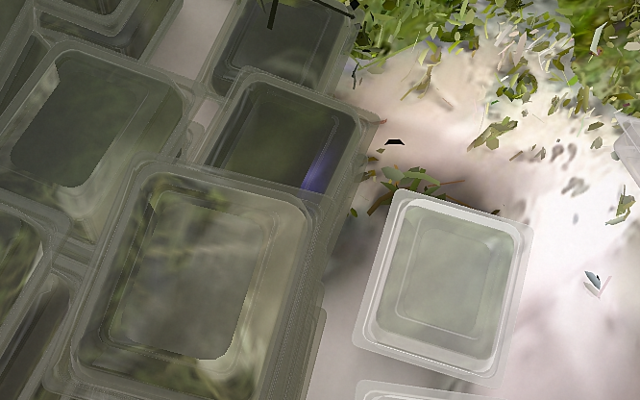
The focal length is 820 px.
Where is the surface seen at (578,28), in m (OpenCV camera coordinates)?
(0.239, -0.158, 0.751)

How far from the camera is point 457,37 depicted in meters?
0.73

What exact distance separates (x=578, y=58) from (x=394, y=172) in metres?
0.23

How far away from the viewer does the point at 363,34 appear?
0.69 metres

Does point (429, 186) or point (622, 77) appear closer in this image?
point (429, 186)

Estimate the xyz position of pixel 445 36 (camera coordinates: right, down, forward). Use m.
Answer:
(0.114, -0.149, 0.743)

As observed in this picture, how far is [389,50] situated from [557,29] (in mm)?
160

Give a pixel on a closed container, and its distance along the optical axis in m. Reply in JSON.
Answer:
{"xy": [207, 273], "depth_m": 0.383}

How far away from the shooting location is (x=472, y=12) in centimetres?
73.1

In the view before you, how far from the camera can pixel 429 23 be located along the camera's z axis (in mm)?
729

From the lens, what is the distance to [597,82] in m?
0.72

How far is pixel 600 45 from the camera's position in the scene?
0.73m

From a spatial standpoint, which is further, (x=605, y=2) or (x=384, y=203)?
(x=605, y=2)

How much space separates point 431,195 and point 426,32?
0.579ft

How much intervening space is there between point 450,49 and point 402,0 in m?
0.06

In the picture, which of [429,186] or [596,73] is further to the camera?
[596,73]

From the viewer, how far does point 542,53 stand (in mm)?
737

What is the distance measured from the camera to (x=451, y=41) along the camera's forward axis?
0.74 meters
